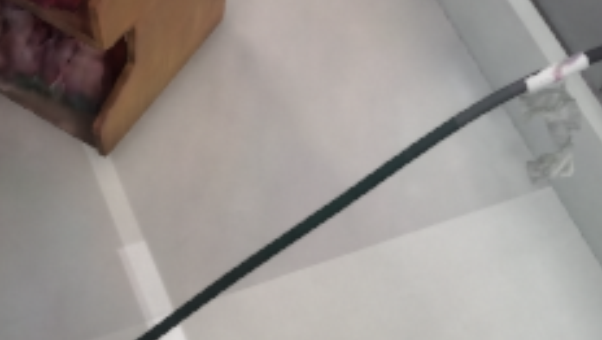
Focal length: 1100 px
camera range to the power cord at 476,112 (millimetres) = 673
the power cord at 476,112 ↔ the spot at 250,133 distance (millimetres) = 275
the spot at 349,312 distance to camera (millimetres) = 831
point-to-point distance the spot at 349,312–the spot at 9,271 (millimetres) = 260
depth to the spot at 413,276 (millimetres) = 854
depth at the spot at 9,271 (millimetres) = 813
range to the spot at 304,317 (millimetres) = 824
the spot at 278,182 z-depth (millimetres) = 884
